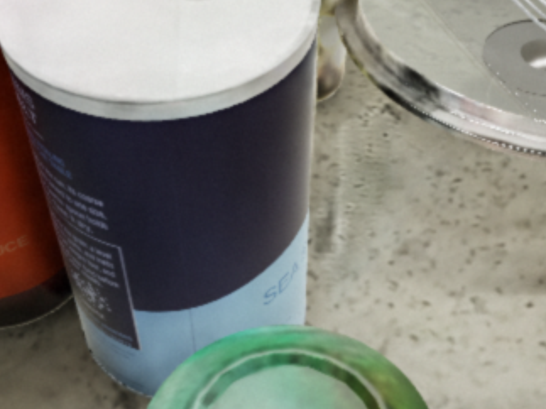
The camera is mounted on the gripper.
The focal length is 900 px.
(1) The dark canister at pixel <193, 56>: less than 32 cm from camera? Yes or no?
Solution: Yes
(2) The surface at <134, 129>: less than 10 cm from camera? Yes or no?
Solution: No
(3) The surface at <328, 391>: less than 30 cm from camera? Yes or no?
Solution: Yes
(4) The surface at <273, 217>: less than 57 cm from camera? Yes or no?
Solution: Yes
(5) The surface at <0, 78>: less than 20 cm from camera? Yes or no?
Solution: No
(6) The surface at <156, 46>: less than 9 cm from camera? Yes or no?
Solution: No
